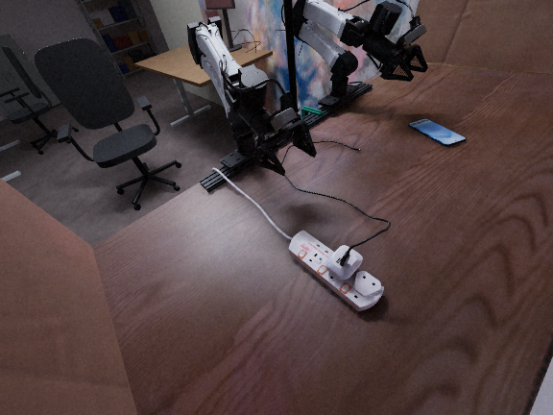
What's the spatial distance between pixel 316,79 and the usb charger block at 346,271? [metres] Answer: 1.705 m
distance camera the white plug at 367,284
[metres] Answer: 0.429 m
what is distance of the white power strip at 319,255 to the camera
[metres] Answer: 0.485 m
How much is the distance from pixel 199,170 to the white power strip at 319,255? [metres] Answer: 1.882 m
